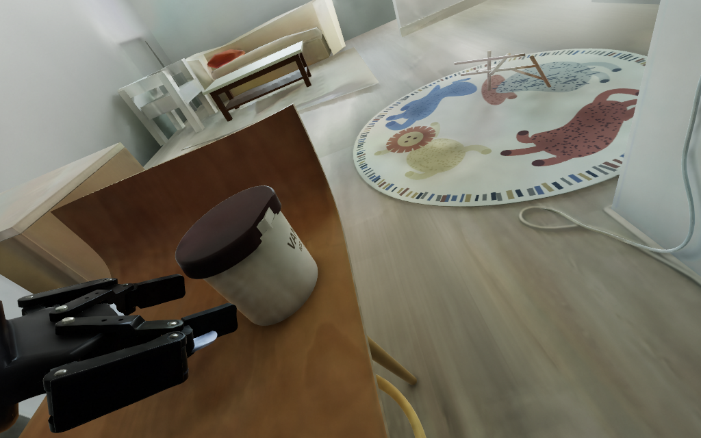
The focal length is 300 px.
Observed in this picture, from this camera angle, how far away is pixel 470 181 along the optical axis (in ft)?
4.11

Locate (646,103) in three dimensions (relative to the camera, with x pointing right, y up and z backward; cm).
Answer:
(69.3, 27.0, -71.3)

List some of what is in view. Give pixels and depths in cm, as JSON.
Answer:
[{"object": "ice cream tub", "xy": [250, 283], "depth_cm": 25.4}]

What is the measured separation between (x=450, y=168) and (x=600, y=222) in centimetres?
59.2

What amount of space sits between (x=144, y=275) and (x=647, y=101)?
107.8 cm

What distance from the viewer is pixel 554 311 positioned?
2.560ft

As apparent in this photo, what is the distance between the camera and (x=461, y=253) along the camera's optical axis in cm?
101.4

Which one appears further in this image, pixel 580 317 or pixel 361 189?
pixel 361 189

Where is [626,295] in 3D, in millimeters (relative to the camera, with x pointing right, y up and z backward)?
(679, -188, -749)

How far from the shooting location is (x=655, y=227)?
0.80 m

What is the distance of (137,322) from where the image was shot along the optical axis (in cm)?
18.8

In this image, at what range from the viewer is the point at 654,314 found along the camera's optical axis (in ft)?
2.30

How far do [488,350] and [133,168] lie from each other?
1.21 m

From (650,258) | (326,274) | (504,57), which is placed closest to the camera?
(326,274)

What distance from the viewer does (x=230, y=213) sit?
0.28m

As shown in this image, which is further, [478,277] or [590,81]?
[590,81]

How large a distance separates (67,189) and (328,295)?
875 mm

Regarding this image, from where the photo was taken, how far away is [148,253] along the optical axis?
43.3cm
